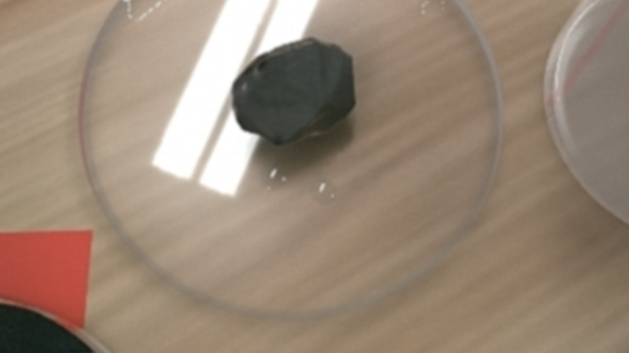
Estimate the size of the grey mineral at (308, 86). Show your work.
Physical size ≈ 2.6 cm
Edges: (232, 111), (352, 73)
Size in the image = sqrt((352 - 232)^2 + (111 - 73)^2) = 126 px
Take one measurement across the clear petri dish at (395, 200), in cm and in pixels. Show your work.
Physical size ≈ 9.4 cm
Edges: (78, 119), (503, 119)
Size in the image = 503 - 78 = 425 px
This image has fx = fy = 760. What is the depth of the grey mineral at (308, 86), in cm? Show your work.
Distance = focal length * physical size / size in the image = 760 * 2.6 / 126 = 15.7 cm
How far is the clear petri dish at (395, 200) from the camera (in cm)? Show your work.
Distance = focal length * physical size / size in the image = 760 * 9.4 / 425 = 16.8 cm
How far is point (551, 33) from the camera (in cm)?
17.5
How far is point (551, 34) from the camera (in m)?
0.175
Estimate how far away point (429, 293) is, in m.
0.154
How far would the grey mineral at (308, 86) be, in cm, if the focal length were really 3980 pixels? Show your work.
Distance = focal length * physical size / size in the image = 3980 * 2.6 / 126 = 82.1 cm
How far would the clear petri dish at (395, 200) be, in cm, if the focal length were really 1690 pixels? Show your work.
Distance = focal length * physical size / size in the image = 1690 * 9.4 / 425 = 37.4 cm
